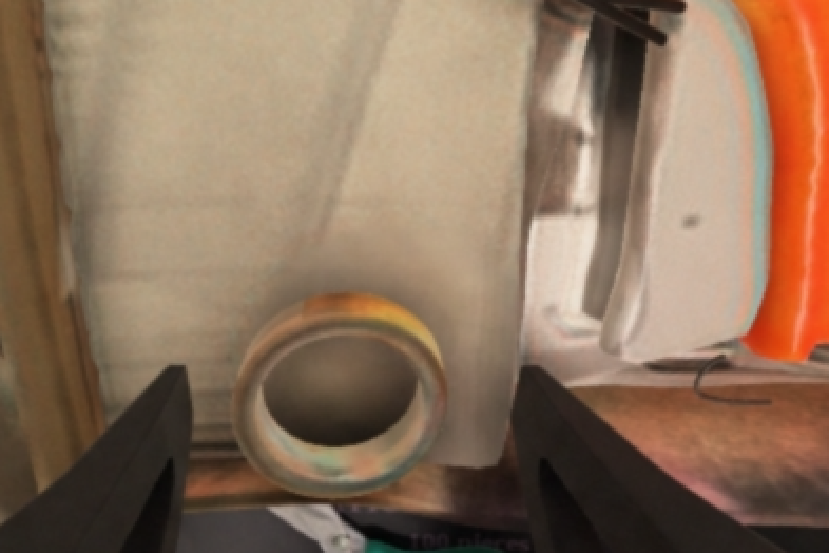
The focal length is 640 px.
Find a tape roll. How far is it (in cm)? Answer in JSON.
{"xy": [315, 480], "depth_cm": 12.2}
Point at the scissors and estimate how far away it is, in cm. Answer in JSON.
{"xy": [321, 526], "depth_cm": 19.9}
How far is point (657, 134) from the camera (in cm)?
12.1
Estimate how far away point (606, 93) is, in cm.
13.6
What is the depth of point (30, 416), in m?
0.121
